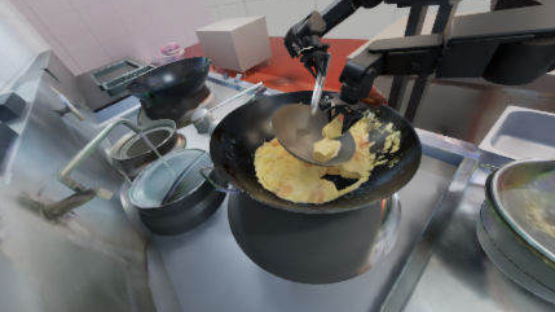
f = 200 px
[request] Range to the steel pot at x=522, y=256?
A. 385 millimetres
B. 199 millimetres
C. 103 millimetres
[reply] A. 385 millimetres
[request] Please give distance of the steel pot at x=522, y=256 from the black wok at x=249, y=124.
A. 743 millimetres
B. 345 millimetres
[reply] A. 743 millimetres
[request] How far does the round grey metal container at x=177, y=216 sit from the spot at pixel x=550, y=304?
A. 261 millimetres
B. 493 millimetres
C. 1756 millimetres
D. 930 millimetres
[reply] D. 930 millimetres
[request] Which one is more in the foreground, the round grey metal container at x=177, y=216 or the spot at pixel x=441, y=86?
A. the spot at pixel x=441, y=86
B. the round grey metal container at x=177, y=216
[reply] B. the round grey metal container at x=177, y=216
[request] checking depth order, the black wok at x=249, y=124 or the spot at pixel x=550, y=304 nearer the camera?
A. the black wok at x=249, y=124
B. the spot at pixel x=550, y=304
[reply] B. the spot at pixel x=550, y=304
